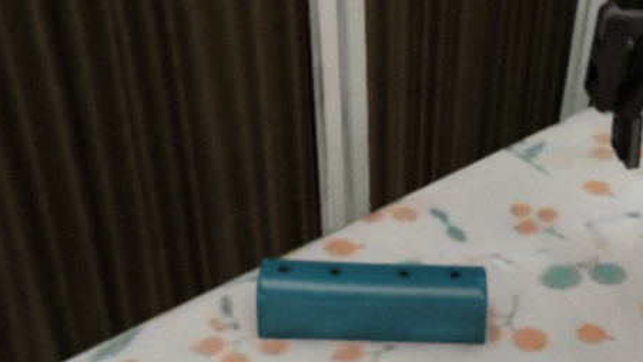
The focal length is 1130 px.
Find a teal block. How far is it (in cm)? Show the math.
Position in the image: (345, 294)
Opposite edges: (256, 298), (487, 304)
Apparent size = sqrt((487 - 256)^2 + (304 - 298)^2) = 231 px
Actual size ≈ 16.5 cm
Depth = focal length * actual size / apparent size = 1130 * 16.5 / 231 = 80.7 cm
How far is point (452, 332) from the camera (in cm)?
82.1
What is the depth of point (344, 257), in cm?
90.2
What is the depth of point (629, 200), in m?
0.99
